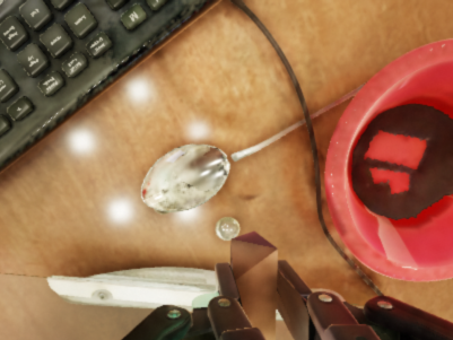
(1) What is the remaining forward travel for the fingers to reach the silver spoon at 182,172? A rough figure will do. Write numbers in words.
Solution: Nine centimetres.
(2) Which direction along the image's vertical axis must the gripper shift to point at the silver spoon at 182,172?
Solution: Up.
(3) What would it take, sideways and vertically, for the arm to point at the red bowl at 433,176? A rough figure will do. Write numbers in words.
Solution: Right: fifteen centimetres, then up: four centimetres.
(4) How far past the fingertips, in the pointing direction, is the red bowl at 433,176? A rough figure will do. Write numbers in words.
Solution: Nine centimetres.
